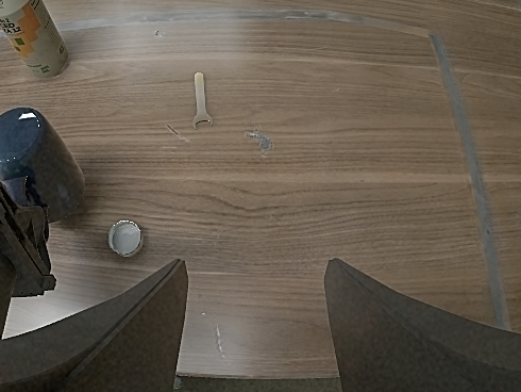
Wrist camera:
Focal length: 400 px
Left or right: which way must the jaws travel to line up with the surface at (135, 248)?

The surface at (135, 248)? left.

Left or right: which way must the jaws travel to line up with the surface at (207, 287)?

The surface at (207, 287)? left.

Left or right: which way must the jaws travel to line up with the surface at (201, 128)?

The surface at (201, 128)? left.

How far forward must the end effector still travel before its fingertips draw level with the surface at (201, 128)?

The surface at (201, 128) is 322 mm ahead.

